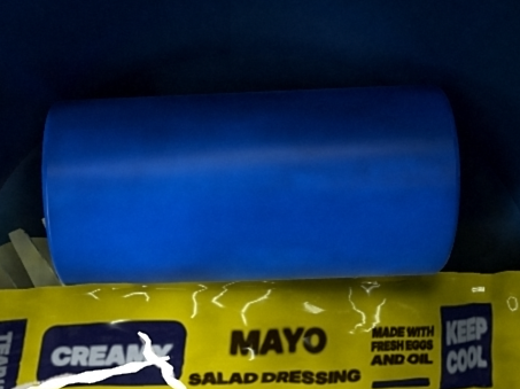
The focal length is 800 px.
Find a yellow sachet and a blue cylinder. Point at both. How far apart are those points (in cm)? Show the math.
Yellow sachet: at (342, 343), depth ≈ 13.2 cm
Blue cylinder: at (327, 192), depth ≈ 11.4 cm
Gap across the image ≈ 2.3 cm
Depth gap = 13.2 - 11.4 = 1.8 cm
Distance = sqrt(gap across the image^2 + depth gap^2) = sqrt(2.3^2 + 1.8^2) = 2.9 cm
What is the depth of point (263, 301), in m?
0.13
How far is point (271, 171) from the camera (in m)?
0.11
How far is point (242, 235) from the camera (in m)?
0.12
